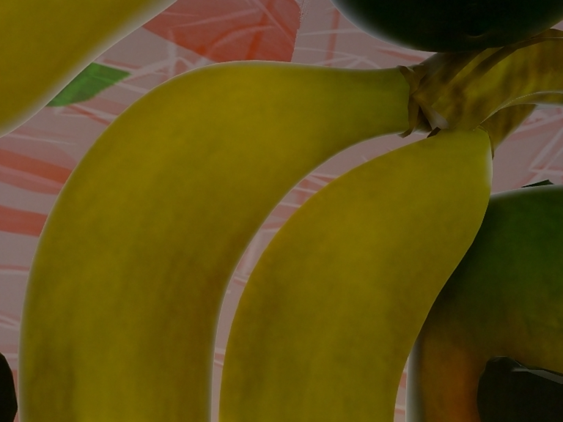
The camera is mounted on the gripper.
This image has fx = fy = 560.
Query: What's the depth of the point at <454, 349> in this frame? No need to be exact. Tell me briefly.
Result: From the lens, the point at <454, 349> is about 11cm away.
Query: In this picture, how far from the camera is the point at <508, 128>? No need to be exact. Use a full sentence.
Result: From the look of it, the point at <508, 128> is 13cm from the camera.
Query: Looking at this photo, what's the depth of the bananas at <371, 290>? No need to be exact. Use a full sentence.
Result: From the viewpoint of this photo, the bananas at <371, 290> is 9cm away.
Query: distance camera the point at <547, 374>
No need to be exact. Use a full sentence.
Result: From the viewpoint of this photo, the point at <547, 374> is 8cm away.
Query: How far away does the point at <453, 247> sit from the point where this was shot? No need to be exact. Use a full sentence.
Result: The distance from the camera to the point at <453, 247> is 10cm.
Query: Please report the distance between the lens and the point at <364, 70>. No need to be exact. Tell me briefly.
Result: The point at <364, 70> sits 13cm from the camera.
